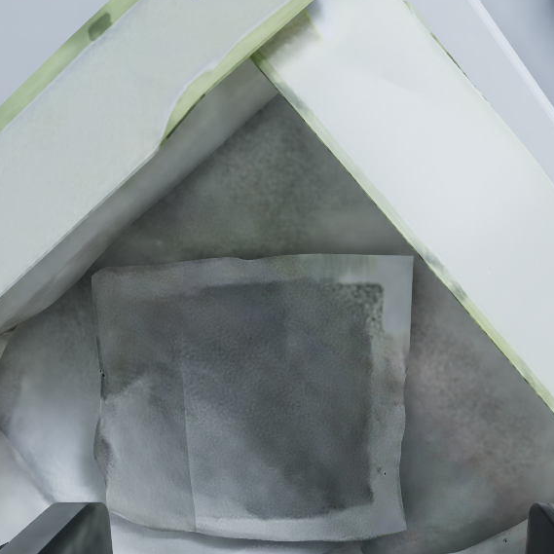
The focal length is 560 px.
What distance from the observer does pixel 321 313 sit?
0.395 ft

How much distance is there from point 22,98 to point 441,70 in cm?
5.3

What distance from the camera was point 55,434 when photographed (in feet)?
0.517

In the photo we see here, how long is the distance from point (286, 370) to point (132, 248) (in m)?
0.050

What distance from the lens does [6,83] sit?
0.670ft

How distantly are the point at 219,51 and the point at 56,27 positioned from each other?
0.155 metres

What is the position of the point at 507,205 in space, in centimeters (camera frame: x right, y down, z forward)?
(3.1, -0.9, 7.3)

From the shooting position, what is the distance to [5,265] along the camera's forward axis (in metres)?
0.074

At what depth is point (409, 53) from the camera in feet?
0.244

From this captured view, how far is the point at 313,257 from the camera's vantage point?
121mm

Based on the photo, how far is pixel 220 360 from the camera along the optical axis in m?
0.121

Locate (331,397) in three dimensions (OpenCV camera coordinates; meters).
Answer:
(0.012, 0.027, 0.120)

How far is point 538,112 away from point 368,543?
0.150 meters

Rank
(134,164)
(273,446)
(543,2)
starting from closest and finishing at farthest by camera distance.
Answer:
(134,164) → (273,446) → (543,2)

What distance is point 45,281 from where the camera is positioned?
131 millimetres

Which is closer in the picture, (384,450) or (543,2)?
(384,450)

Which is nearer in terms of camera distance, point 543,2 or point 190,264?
point 190,264
